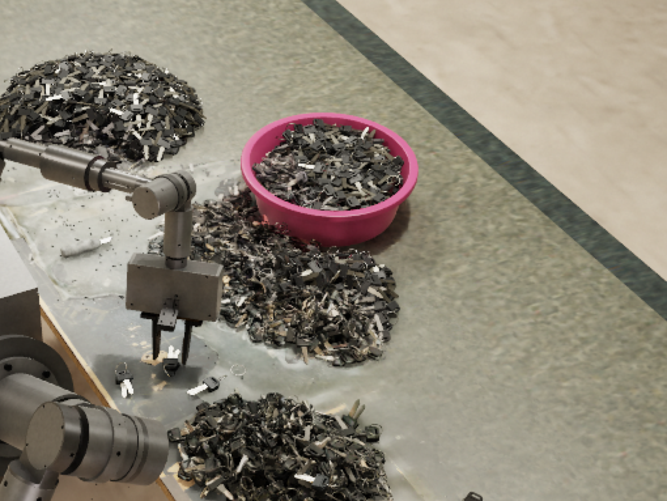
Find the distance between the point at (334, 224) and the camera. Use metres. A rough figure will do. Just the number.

2.7

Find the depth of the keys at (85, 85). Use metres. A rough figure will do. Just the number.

3.0

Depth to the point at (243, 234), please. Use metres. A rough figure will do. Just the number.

2.7

